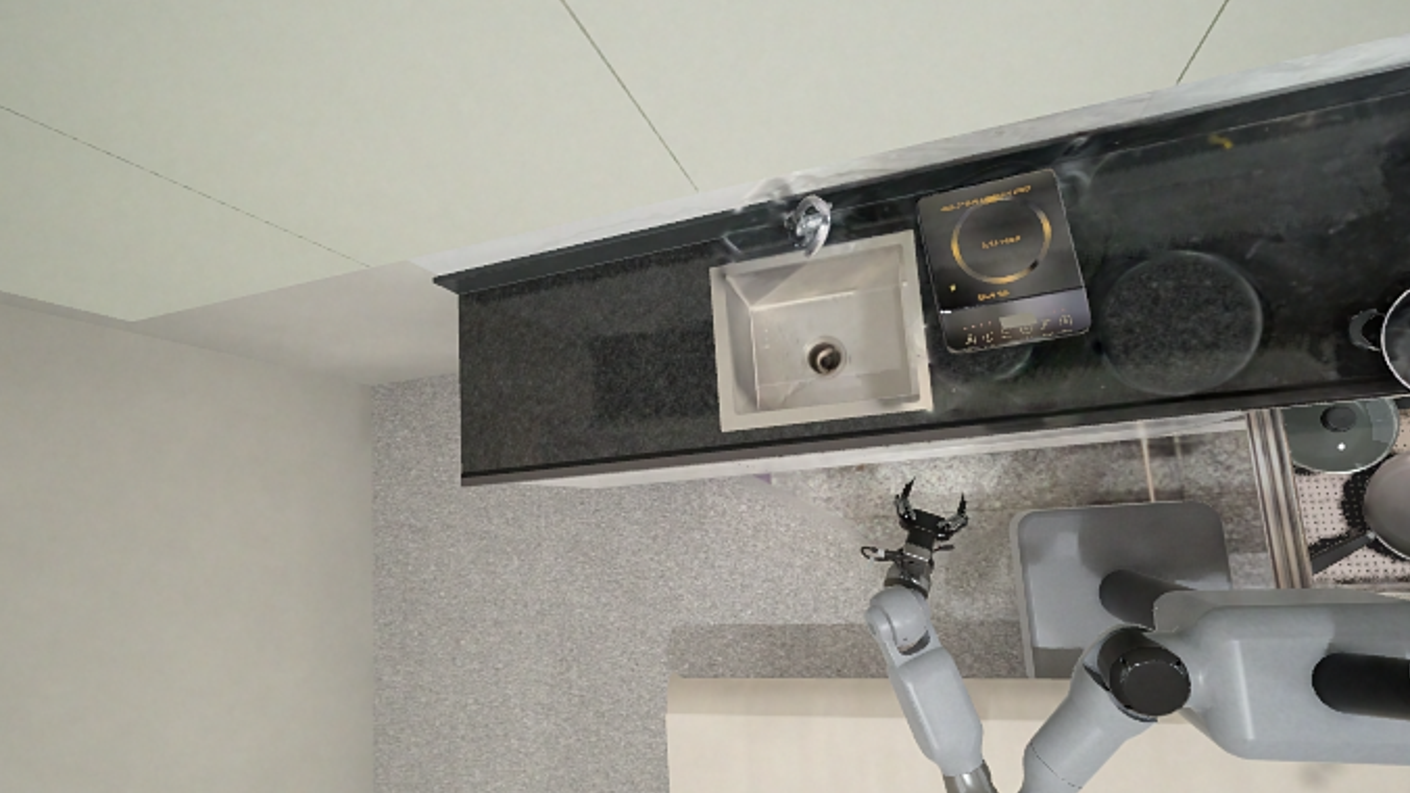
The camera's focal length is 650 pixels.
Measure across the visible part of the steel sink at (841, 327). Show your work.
Physical size ≈ 45.3 cm
Opposite edges: (715, 342), (921, 319)
Size in pixels = √((921 − 715)² + (342 − 319)²) = 207 px
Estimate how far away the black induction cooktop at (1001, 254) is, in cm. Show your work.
Physical size ≈ 32.9 cm
Opposite edges: (985, 183), (1021, 343)
Size in pixels = √((1021 − 985)² + (343 − 183)²) = 164 px
Distance = focal length × physical size ÷ size in pixels = 650 × 32.9 ÷ 164 = 130.4 cm
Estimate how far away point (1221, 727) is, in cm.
85.3
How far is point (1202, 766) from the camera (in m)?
1.29
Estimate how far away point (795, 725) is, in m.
1.54
